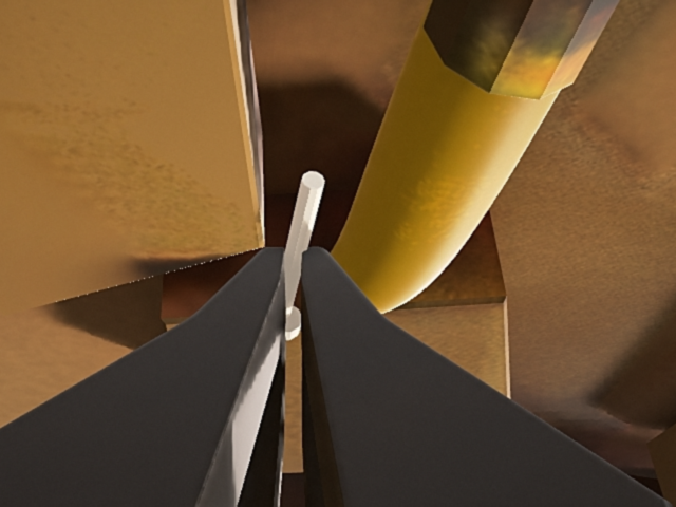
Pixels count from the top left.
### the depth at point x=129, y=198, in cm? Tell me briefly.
Looks like 20.3 cm.

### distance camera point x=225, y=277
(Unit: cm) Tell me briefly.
About 24.9 cm.

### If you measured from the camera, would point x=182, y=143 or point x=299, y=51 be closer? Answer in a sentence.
Point x=182, y=143 is closer.

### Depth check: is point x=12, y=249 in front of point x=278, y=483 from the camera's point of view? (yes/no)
No.

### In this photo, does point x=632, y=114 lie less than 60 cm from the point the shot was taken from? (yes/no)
Yes.

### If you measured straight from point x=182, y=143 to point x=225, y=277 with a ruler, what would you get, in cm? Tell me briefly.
Best guess: 6.5 cm.

